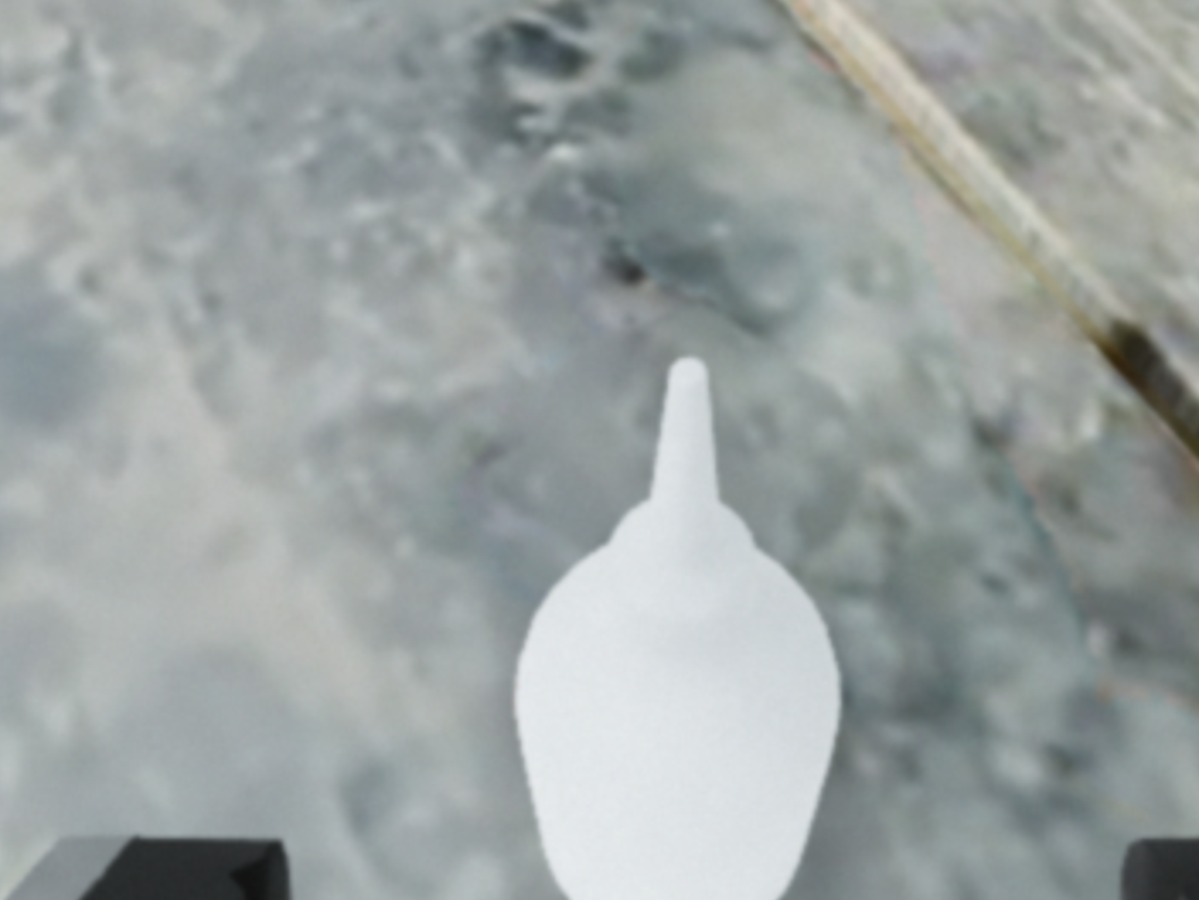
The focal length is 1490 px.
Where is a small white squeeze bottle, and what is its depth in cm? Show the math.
Pixel: (655, 847)
Opposite edges: (514, 692), (824, 623)
Span in the image = √((824 − 514)² + (692 − 623)²) = 318 px
Actual span ≈ 2.9 cm
Depth = focal length × actual span / span in the image = 1490 × 2.9 / 318 = 13.6 cm
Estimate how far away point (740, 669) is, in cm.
12.4
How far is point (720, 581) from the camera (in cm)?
11.6
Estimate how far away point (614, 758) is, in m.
0.13
